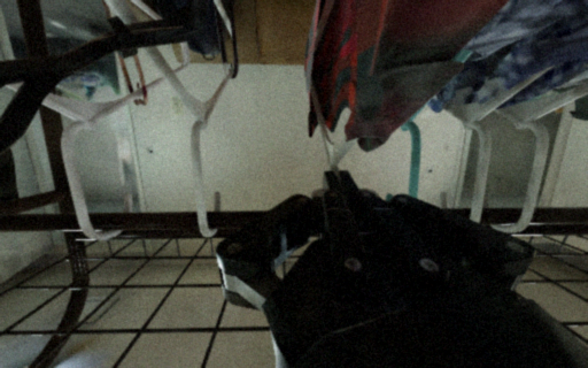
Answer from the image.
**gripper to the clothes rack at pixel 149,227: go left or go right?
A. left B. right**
A. left

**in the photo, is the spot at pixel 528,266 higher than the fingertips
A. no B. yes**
A. no

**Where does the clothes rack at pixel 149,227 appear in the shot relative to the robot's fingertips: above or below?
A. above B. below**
B. below

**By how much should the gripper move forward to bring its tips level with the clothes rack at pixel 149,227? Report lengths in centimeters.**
0.9 cm

